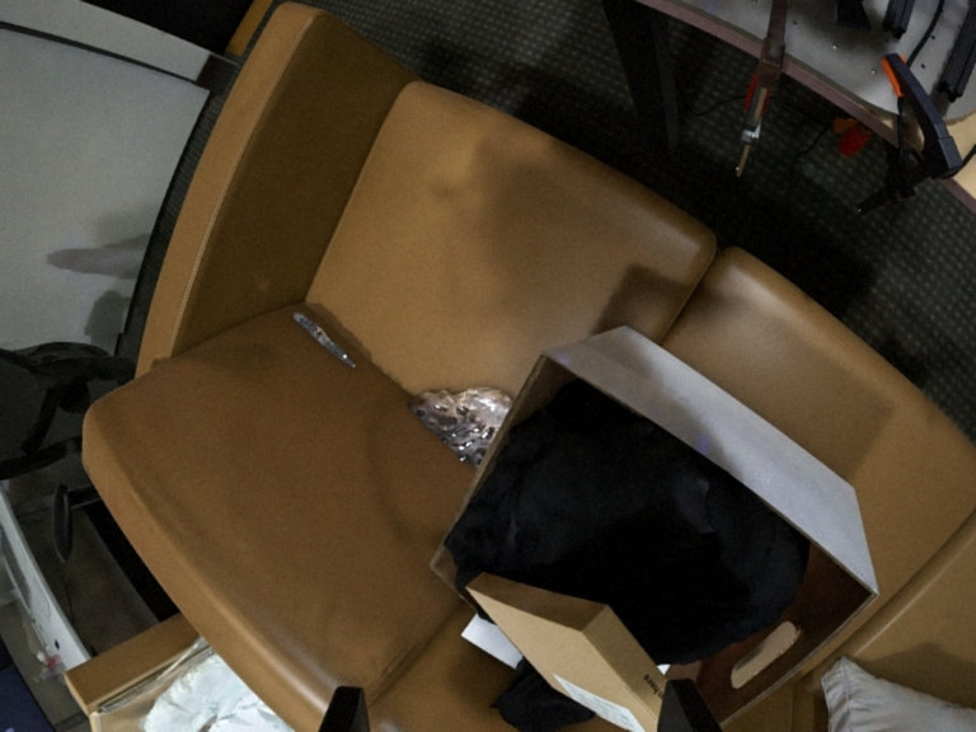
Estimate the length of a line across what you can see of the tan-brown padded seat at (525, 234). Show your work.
Physical size ~ 42.4 cm
Edges: (447, 392), (570, 146)
Size in the image = sqrt((570 - 447)**2 + (392 - 146)**2) = 275 px
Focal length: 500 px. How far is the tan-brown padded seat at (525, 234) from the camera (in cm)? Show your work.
Distance = focal length * physical size / size in the image = 500 * 42.4 / 275 = 77.1 cm
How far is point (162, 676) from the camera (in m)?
0.593
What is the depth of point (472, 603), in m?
0.556
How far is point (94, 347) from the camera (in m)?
1.260
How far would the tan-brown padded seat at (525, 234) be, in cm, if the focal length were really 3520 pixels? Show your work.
Distance = focal length * physical size / size in the image = 3520 * 42.4 / 275 = 542.7 cm
